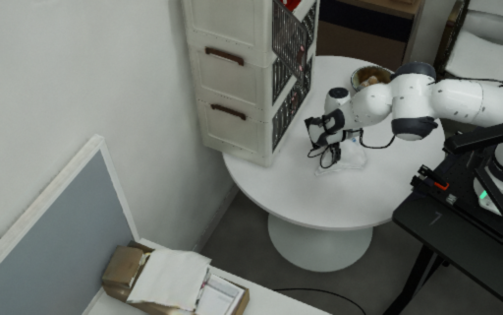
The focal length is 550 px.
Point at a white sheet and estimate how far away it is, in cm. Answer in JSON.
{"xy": [181, 286], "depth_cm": 176.6}
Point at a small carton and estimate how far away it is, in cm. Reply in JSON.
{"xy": [124, 271], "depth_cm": 177.7}
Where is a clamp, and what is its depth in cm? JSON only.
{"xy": [423, 168], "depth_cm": 179.9}
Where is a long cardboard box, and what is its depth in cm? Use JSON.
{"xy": [114, 290], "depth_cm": 178.3}
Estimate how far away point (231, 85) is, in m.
1.899
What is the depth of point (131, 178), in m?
1.904
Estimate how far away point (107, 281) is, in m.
1.770
